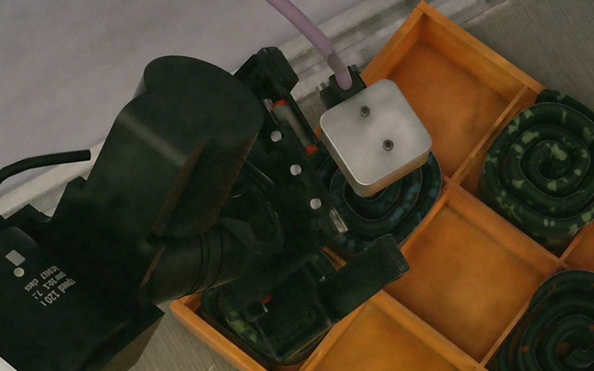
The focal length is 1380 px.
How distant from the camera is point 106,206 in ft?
1.950

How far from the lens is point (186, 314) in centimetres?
85.5

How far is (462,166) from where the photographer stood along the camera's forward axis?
2.888ft

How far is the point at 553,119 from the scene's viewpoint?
2.887 feet

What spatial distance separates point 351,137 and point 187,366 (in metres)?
0.296

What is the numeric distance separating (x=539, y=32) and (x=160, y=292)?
42.0 cm

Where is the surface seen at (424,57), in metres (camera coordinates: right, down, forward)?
(0.088, -0.088, 0.947)

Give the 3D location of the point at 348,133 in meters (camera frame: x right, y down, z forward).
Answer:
(0.024, -0.025, 0.655)

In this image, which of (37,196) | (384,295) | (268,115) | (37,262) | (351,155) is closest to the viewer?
(37,262)

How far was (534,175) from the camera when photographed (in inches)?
34.20

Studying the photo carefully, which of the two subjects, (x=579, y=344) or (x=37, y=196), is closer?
(x=579, y=344)

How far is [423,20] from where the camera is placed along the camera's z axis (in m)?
0.921

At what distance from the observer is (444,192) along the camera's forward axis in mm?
876

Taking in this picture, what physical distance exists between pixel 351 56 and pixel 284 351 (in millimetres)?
290

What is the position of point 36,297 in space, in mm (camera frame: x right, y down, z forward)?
(-108, 46, 572)

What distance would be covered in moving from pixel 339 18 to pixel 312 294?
337mm

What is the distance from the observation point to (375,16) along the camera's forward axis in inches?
39.87

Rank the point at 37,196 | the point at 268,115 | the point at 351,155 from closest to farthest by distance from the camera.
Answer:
1. the point at 351,155
2. the point at 268,115
3. the point at 37,196

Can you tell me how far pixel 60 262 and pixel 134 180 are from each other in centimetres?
5.1

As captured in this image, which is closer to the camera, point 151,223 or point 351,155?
point 151,223

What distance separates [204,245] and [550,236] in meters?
0.295

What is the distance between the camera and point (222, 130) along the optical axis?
0.589m

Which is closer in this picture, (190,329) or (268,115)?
(268,115)
